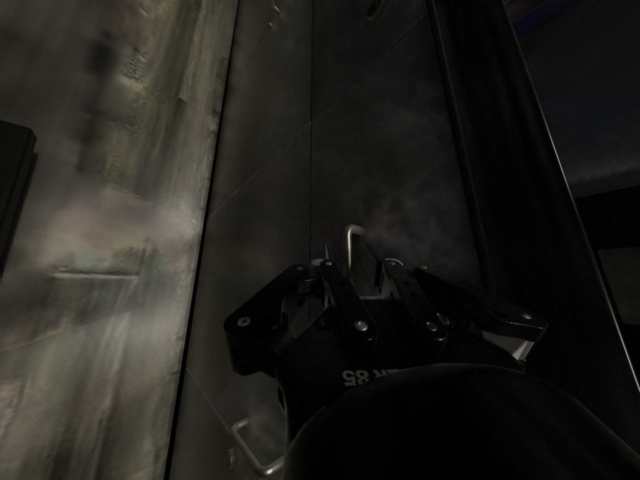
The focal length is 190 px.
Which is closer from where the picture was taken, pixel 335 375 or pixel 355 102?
pixel 335 375

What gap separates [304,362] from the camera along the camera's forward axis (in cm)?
6.4

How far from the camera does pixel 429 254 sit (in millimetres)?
144

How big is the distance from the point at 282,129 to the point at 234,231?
10.14 inches

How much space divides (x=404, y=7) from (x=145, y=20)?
41.13 inches

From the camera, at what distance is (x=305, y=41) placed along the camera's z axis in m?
0.36

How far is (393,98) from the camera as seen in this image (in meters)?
0.19

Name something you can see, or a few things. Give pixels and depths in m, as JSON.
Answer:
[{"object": "cupboard", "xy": [257, 11], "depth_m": 0.667}]

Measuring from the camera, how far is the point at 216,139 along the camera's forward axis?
31.68 inches

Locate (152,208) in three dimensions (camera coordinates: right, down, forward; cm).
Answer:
(-54.6, -10.3, 62.0)

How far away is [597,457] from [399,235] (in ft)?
0.48

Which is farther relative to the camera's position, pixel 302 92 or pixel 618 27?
pixel 302 92

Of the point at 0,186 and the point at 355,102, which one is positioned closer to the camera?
the point at 355,102

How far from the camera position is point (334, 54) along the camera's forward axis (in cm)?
28.1

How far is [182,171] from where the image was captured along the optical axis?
698 mm

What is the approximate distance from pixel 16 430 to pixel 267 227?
696mm

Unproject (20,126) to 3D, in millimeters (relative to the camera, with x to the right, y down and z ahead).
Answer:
(-647, -245, 412)

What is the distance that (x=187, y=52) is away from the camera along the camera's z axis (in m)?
0.78
